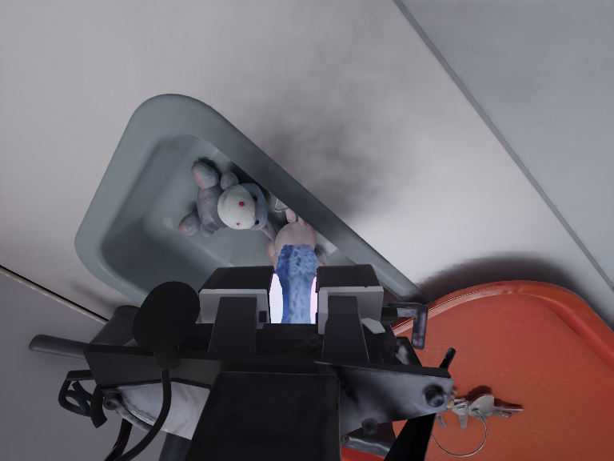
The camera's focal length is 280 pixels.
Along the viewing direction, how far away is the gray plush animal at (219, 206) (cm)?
~20.3 cm.
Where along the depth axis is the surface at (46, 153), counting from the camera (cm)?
~17.0 cm.
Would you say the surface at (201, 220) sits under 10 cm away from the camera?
No.
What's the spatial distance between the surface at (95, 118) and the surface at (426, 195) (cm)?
~18.8 cm.
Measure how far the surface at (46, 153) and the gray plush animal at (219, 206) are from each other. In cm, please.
~10.5 cm.
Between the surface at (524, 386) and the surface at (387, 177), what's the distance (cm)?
~22.6 cm.
